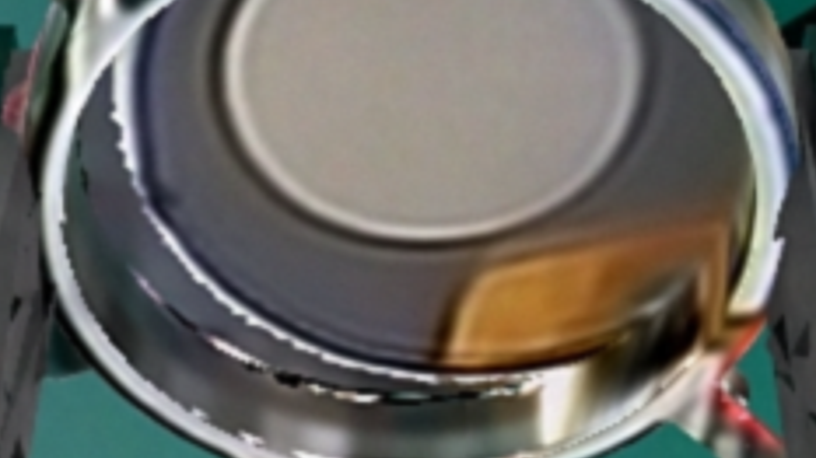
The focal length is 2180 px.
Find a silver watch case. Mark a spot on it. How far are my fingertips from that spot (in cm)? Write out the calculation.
Where the fingertips would meet: pixel (410, 127), depth ≈ 14.0 cm
Silver watch case: pixel (502, 246), depth ≈ 14.1 cm
Forward = object depth - fingertip depth = 14.1 - 14.0 = 0.1 cm
Right of the fingertips ≈ 0.6 cm
Down from the fingertips ≈ 0.8 cm
Total distance = √(forward² + right² + down²) = √(0.1² + 0.6² + 0.8²) = 1.0 cm
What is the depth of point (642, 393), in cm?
14.0
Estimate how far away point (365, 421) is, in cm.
14.6
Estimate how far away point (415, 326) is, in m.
0.145
